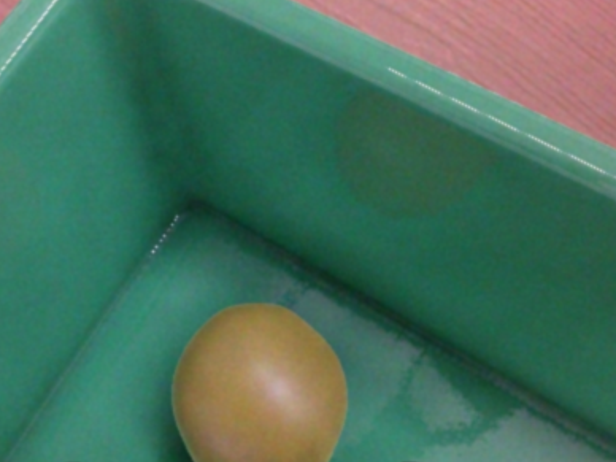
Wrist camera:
| far object the spot at column 211, row 292 vs the yellow pear near column 259, row 445 | The spot at column 211, row 292. |
| the spot at column 485, row 99 or the spot at column 110, row 38 nearer camera | The spot at column 485, row 99. |
| the yellow pear near column 259, row 445 ↔ the spot at column 485, row 99 distance | 12cm. |
| spatial distance the spot at column 556, row 177 to the spot at column 110, row 38 | 13cm. |
| the spot at column 116, row 56 distance from viewpoint | 19cm. |
| the spot at column 556, row 177 distance from viewpoint | 15cm. |
| measured depth of the spot at column 227, row 246 | 27cm. |
